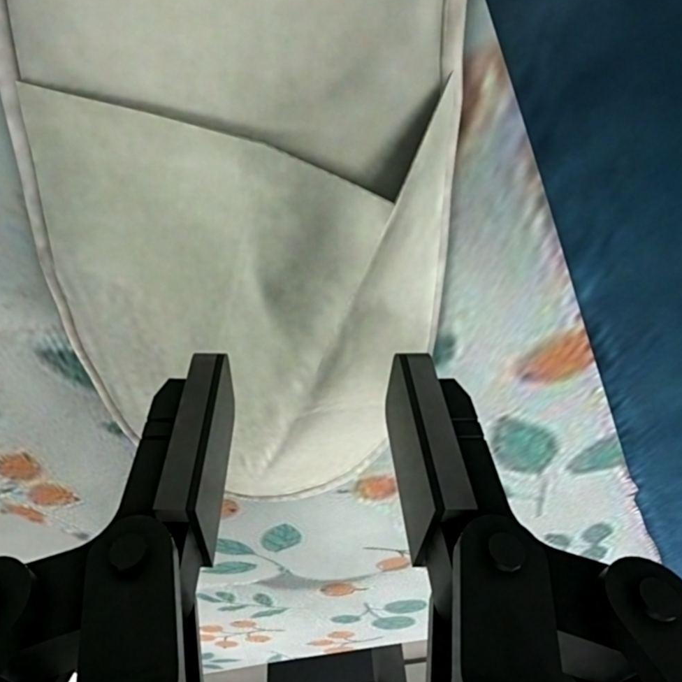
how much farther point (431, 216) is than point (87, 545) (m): 0.044
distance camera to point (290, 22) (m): 0.089
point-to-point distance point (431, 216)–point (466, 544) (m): 0.073
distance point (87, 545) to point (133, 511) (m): 0.008
